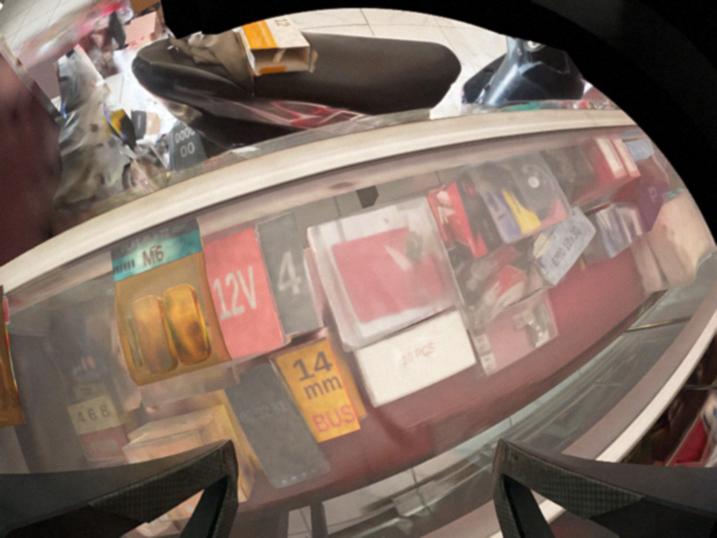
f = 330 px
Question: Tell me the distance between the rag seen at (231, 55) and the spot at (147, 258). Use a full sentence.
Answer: A string stretched from the rag seen at (231, 55) to the spot at (147, 258) would measure 491 mm.

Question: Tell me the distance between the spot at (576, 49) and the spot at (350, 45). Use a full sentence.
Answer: A string stretched from the spot at (576, 49) to the spot at (350, 45) would measure 846 mm.

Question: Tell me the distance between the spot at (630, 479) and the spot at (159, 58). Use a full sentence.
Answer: A string stretched from the spot at (630, 479) to the spot at (159, 58) would measure 747 mm.

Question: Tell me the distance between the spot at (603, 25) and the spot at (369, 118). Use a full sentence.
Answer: A string stretched from the spot at (603, 25) to the spot at (369, 118) would measure 756 mm.

